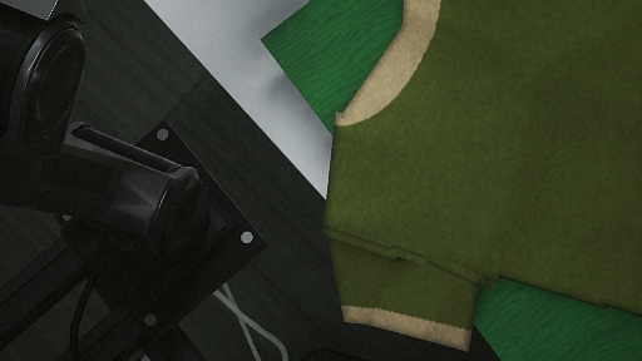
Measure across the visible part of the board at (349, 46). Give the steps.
True size ≈ 9.6 cm
Opposite edges: (295, 87), (402, 7)
Apparent size = √((402 − 295)² + (87 − 7)²) = 134 px
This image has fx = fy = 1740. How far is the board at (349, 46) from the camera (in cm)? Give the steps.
Depth = focal length × true size / apparent size = 1740 × 9.6 / 134 = 124.7 cm
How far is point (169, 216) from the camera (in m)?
1.139
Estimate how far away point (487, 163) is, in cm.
121.8
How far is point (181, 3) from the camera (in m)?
1.371
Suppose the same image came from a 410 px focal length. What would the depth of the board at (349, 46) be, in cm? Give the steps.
Depth = focal length × true size / apparent size = 410 × 9.6 / 134 = 29.4 cm
